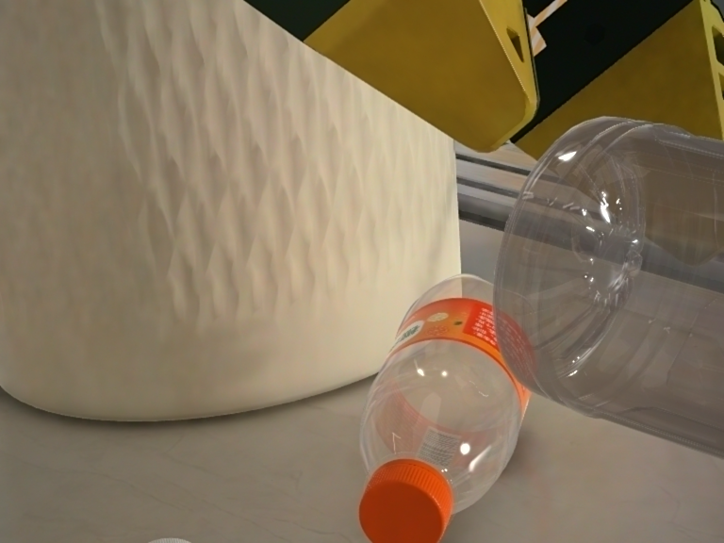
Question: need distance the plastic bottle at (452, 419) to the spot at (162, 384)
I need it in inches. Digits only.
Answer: 6.8

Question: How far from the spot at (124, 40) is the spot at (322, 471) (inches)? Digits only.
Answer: 7.1

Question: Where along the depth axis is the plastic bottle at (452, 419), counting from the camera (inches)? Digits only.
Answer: 26.0

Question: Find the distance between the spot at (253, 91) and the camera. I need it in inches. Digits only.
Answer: 29.5

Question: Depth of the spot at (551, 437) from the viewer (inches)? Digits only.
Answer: 29.0

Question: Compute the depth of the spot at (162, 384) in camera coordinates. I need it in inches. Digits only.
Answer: 31.2

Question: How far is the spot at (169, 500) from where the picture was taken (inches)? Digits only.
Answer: 28.8

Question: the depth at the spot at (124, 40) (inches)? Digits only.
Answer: 28.9

